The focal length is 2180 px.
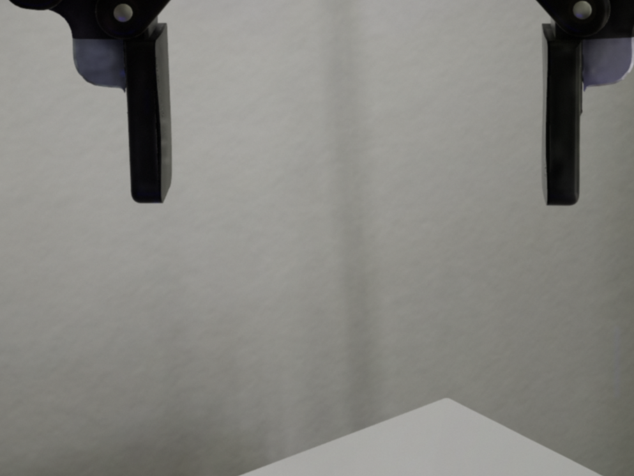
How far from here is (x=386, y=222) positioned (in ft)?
5.090

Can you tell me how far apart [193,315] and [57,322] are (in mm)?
108

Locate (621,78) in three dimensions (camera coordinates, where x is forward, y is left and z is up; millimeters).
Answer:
(478, -67, 35)

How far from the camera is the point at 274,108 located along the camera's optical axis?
1461 mm

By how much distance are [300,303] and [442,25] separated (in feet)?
0.721

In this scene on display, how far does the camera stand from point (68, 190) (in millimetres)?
1378

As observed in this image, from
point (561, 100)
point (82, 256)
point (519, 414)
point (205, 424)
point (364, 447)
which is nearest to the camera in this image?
point (561, 100)

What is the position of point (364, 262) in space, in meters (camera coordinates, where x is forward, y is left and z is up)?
(1.549, -0.034, -0.018)

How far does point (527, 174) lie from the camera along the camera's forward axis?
1625mm

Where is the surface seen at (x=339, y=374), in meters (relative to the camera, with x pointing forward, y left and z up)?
(1.565, -0.016, -0.098)

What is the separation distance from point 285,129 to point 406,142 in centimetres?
11.1

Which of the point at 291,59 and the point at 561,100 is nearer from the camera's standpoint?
the point at 561,100

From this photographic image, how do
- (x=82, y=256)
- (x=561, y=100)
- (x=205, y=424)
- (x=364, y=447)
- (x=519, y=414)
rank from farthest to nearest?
(x=519, y=414) > (x=205, y=424) > (x=82, y=256) > (x=364, y=447) > (x=561, y=100)

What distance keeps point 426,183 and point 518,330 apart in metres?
0.168

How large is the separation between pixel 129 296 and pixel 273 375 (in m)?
0.146

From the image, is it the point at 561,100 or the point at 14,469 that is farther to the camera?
the point at 14,469

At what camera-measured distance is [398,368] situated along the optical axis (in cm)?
159.9

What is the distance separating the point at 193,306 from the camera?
1.466 m

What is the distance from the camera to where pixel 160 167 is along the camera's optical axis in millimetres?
486

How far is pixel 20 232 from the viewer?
1.364 m

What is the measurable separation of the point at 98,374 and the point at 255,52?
9.29 inches

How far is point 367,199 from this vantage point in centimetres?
153.4

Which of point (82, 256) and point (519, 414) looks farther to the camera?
point (519, 414)
